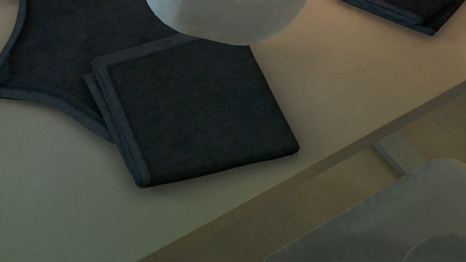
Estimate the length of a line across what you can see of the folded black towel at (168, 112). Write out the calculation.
Actual size ≈ 15.5 cm
Opposite edges: (109, 130), (268, 84)
Apparent size = √((268 − 109)² + (130 − 84)²) = 166 px
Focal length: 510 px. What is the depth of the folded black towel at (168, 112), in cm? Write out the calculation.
Depth = focal length × actual size / apparent size = 510 × 15.5 / 166 = 47.6 cm
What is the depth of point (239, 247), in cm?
118.9
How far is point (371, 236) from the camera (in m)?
0.888
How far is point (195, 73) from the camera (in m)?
0.494
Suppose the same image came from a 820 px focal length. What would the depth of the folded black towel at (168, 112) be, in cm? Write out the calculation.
Depth = focal length × actual size / apparent size = 820 × 15.5 / 166 = 76.6 cm
